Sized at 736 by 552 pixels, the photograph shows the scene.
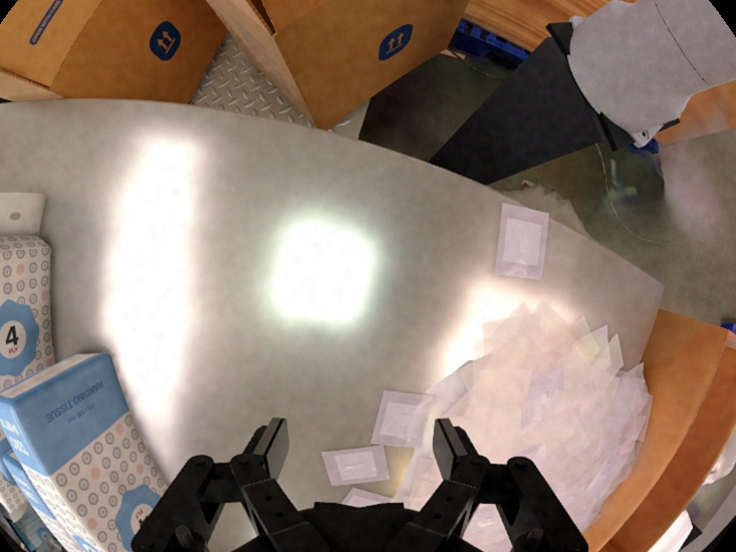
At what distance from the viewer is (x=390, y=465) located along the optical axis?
0.948 feet

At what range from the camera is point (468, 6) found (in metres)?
0.724

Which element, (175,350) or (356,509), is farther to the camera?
(175,350)

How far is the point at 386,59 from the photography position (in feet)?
1.355

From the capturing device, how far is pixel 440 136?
1.003 m

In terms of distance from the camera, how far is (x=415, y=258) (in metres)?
0.263

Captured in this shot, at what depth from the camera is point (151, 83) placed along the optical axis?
0.381 meters

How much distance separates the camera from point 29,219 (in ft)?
0.707

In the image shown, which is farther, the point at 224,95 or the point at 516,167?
the point at 224,95

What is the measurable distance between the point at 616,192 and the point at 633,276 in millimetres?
1186

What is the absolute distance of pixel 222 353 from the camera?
0.881 feet

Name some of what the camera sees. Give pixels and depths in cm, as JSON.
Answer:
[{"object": "blue pallet", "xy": [478, 41], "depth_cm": 84.1}, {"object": "small packet", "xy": [375, 466], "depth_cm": 28.2}]

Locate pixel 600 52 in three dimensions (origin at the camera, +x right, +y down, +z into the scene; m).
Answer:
(0.245, -0.234, 0.192)

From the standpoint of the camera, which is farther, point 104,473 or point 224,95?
point 224,95

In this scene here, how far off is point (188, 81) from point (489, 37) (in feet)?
3.329

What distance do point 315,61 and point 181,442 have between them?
48.7 centimetres

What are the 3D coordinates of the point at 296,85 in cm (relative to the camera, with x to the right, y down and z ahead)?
(-9.0, -24.3, 33.1)

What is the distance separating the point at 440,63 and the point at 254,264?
114.2 centimetres
